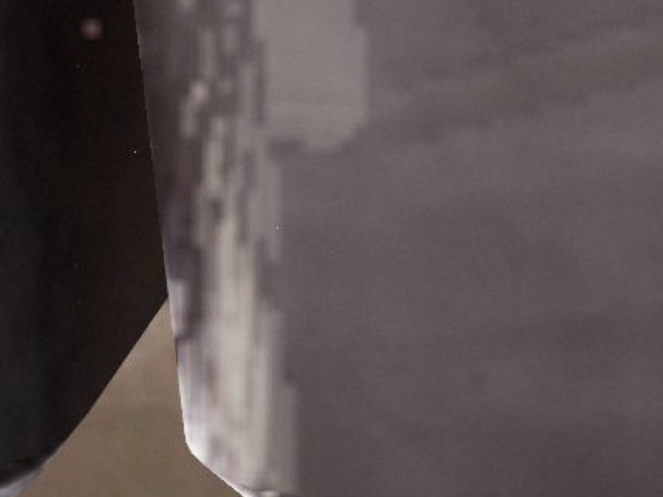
1. Range to the surface at (586, 289)?
Approximately 31.8 cm
2. Does the surface at (234, 11) fall at a range of less than 15 cm from the camera?
No
3. Find the depth of the surface at (23, 306).
Approximately 35.5 cm
4. What distance is there between the surface at (220, 82) and the surface at (78, 0)?
Approximately 6.6 cm
